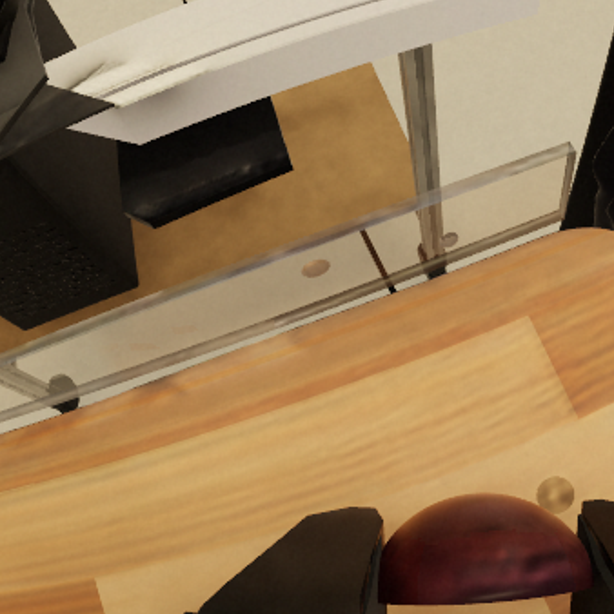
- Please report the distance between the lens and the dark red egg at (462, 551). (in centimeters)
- About 6.2cm from the camera.
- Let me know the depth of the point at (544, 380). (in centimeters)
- Looks like 13.6cm.
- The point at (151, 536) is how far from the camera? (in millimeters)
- 146mm or so.
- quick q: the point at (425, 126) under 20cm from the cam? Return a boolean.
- False
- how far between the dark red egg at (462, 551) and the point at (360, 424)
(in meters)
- That's roughly 0.082m.
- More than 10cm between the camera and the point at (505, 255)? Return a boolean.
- True
